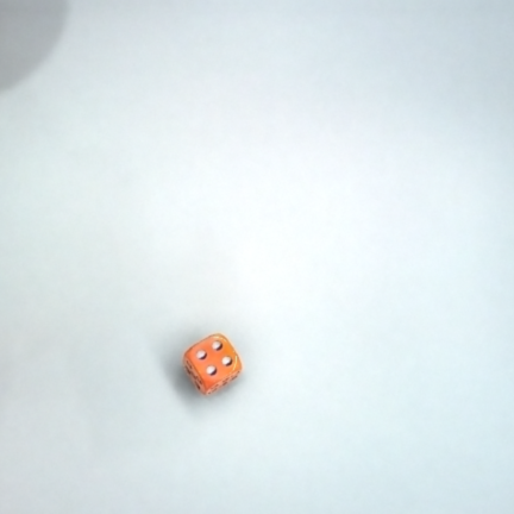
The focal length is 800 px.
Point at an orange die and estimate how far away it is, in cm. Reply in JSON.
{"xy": [213, 362], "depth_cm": 20.8}
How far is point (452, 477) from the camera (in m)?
0.217
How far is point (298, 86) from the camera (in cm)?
26.3
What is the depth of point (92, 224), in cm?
23.2
